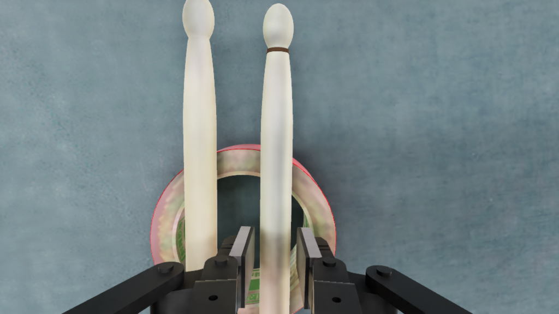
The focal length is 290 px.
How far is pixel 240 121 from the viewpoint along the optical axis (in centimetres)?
19.5

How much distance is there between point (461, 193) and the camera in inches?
7.97

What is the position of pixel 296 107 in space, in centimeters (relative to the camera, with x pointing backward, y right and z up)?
(-19.5, 1.2, 3.4)

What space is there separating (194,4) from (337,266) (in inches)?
5.08

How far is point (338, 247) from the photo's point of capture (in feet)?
0.675

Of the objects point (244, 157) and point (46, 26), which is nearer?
point (244, 157)

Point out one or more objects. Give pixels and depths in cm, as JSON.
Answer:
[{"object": "wooden drumstick", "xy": [196, 207], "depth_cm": 14.2}]

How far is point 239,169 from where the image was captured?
157mm

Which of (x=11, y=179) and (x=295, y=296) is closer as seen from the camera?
(x=295, y=296)

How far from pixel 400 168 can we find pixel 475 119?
0.060 m

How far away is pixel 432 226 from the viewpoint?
0.205 meters

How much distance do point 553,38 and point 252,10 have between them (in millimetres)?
201

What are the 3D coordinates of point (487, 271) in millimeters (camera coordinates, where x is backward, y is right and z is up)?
(-209, 150, -83)

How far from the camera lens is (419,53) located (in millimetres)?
192

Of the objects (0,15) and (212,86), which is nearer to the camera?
(212,86)

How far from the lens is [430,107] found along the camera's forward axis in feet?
0.643

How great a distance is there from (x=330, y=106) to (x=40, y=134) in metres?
0.197

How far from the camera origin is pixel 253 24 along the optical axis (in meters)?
0.189
